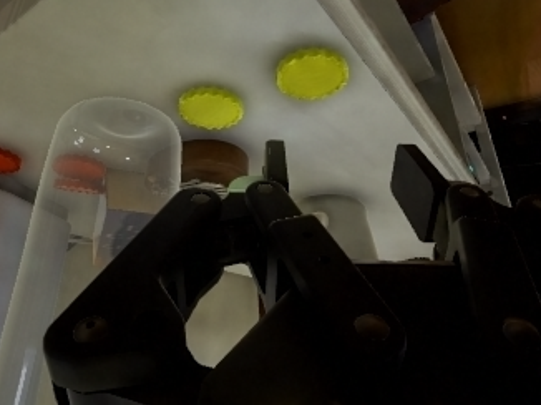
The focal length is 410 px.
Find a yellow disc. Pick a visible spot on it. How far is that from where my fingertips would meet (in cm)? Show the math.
Where the fingertips would meet: at (338, 162), depth ≈ 16.9 cm
Yellow disc: at (317, 70), depth ≈ 17.9 cm
Forward = object depth - fingertip depth = 17.9 - 16.9 = 1.0 cm
Right of the fingertips ≈ -0.7 cm
Down from the fingertips ≈ -4.0 cm
Distance = √(forward² + right² + down²) = √(1.0² + (-0.7)² + (-4.0)²) = 4.2 cm
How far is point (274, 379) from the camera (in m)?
0.07
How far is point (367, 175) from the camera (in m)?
0.29
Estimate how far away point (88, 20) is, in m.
0.16
